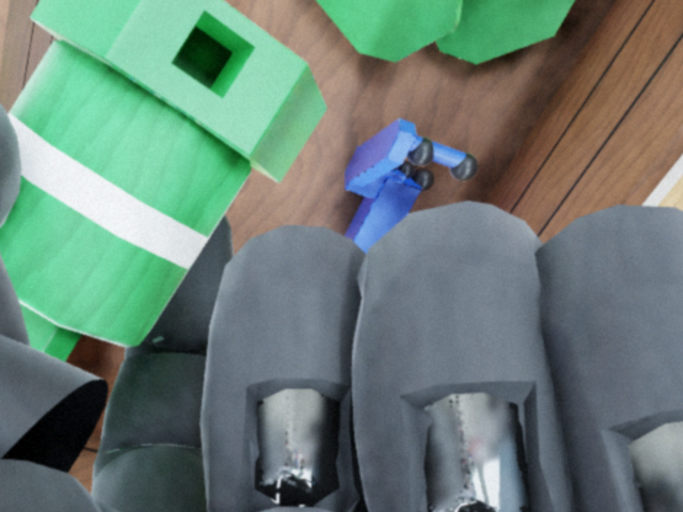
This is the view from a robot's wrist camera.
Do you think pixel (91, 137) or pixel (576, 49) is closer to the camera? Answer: pixel (91, 137)
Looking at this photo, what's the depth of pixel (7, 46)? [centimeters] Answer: 15.4
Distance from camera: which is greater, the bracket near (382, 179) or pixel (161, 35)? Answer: bracket near (382, 179)
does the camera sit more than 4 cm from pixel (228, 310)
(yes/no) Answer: yes
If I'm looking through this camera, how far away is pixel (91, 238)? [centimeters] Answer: 10.5
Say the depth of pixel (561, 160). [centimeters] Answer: 20.9
